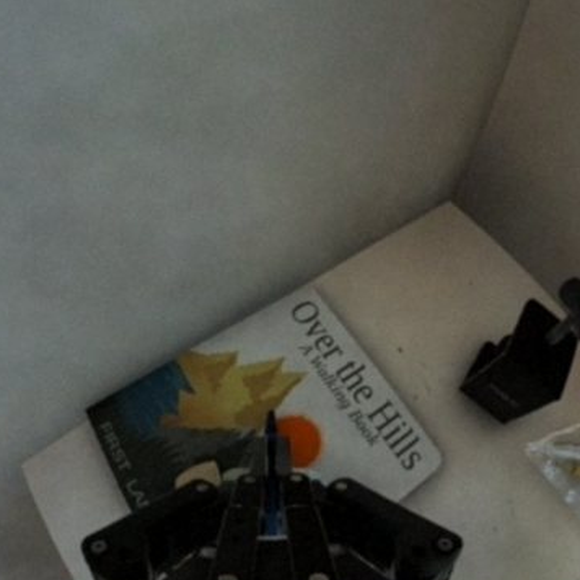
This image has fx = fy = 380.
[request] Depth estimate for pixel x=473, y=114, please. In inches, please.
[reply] 10.6 inches.
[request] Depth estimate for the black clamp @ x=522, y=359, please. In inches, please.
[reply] 7.5 inches.
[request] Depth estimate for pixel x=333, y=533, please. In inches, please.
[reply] 5.0 inches.
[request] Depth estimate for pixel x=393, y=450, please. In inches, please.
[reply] 8.4 inches.
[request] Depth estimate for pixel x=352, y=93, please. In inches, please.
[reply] 6.9 inches.
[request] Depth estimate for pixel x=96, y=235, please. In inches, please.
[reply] 5.6 inches.
